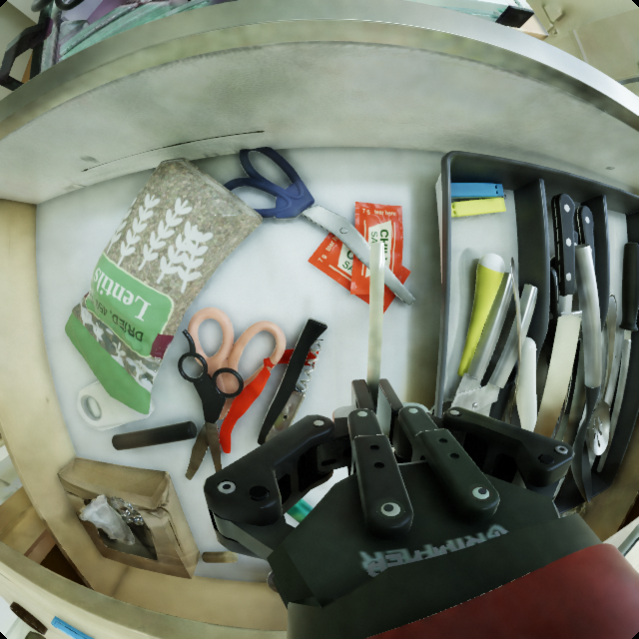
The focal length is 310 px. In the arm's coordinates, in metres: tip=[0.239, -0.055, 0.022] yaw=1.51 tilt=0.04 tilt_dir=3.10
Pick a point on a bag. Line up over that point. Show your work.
Bag: pixel (125, 303)
Where the gripper would land: (348, 349)
Gap right in the picture ≈ -0.177 m
Gap up in the picture ≈ 0.048 m
Picture right, in the arm's axes = (cos(yaw), sin(yaw)) = (cos(1.51), sin(1.51)) = (0.061, 0.998)
Picture up, in the arm's axes = (-sin(yaw), cos(yaw)) = (-0.998, 0.061)
Move = gap right × picture right + gap up × picture up = -0.177 × (0.061, 0.998) + 0.048 × (-0.998, 0.061) = (-0.059, -0.174) m
New position = tip + move = (0.239, -0.055) + (-0.059, -0.174) = (0.180, -0.229) m
Length of the move = √((-0.059)² + (-0.174)²) = 0.184 m
Lined up already (within 0.02 m)? 0.184 ≥ 0.02, so no
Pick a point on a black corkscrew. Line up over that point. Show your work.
Black corkscrew: pixel (281, 413)
Where the gripper would land: (348, 349)
Gap right in the picture ≈ -0.059 m
Gap up in the picture ≈ -0.053 m
Picture right, in the arm's axes = (cos(yaw), sin(yaw)) = (cos(1.51), sin(1.51)) = (0.061, 0.998)
Picture up, in the arm's axes = (-sin(yaw), cos(yaw)) = (-0.998, 0.061)
Move = gap right × picture right + gap up × picture up = -0.059 × (0.061, 0.998) + (-0.053) × (-0.998, 0.061) = (0.049, -0.062) m
New position = tip + move = (0.239, -0.055) + (0.049, -0.062) = (0.288, -0.117) m
Length of the move = √(0.049² + (-0.062)²) = 0.079 m
Lined up already (within 0.02 m)? 0.079 ≥ 0.02, so no
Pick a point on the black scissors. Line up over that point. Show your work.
Black scissors: pixel (216, 397)
Where the gripper would land: (348, 349)
Gap right in the picture ≈ -0.117 m
Gap up in the picture ≈ -0.040 m
Picture right, in the arm's axes = (cos(yaw), sin(yaw)) = (cos(1.51), sin(1.51)) = (0.061, 0.998)
Picture up, in the arm's axes = (-sin(yaw), cos(yaw)) = (-0.998, 0.061)
Move = gap right × picture right + gap up × picture up = -0.117 × (0.061, 0.998) + (-0.040) × (-0.998, 0.061) = (0.033, -0.119) m
New position = tip + move = (0.239, -0.055) + (0.033, -0.119) = (0.272, -0.174) m
Length of the move = √(0.033² + (-0.119)²) = 0.123 m
Lined up already (within 0.02 m)? 0.123 ≥ 0.02, so no
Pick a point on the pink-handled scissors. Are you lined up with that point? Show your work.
Pink-handled scissors: pixel (225, 350)
Where the gripper would land: (348, 349)
Gap right in the picture ≈ -0.105 m
Gap up in the picture ≈ 0.002 m
Picture right, in the arm's axes = (cos(yaw), sin(yaw)) = (cos(1.51), sin(1.51)) = (0.061, 0.998)
Picture up, in the arm's axes = (-sin(yaw), cos(yaw)) = (-0.998, 0.061)
Move = gap right × picture right + gap up × picture up = -0.105 × (0.061, 0.998) + 0.002 × (-0.998, 0.061) = (-0.008, -0.105) m
New position = tip + move = (0.239, -0.055) + (-0.008, -0.105) = (0.231, -0.160) m
Length of the move = √((-0.008)² + (-0.105)²) = 0.105 m
Lined up (within 0.02 m)? 0.105 ≥ 0.02, so no
